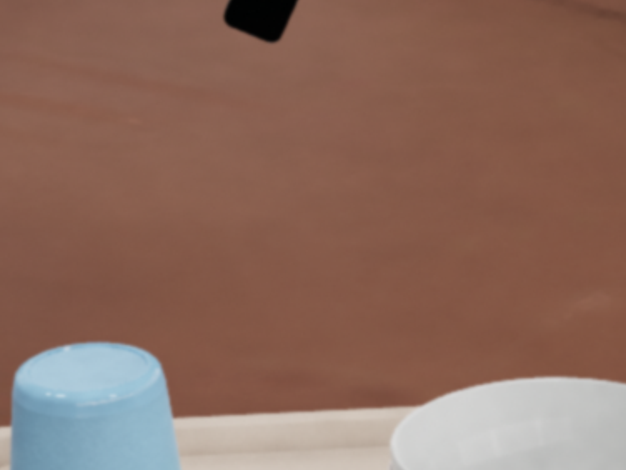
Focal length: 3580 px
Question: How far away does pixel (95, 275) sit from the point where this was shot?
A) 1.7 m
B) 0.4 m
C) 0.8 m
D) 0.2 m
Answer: A) 1.7 m

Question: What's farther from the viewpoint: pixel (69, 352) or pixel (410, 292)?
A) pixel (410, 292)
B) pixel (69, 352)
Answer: A) pixel (410, 292)

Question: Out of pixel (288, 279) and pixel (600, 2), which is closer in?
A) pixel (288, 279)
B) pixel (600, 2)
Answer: A) pixel (288, 279)

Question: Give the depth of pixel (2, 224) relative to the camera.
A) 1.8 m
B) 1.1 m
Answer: A) 1.8 m

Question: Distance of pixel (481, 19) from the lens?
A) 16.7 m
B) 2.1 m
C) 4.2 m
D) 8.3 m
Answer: B) 2.1 m

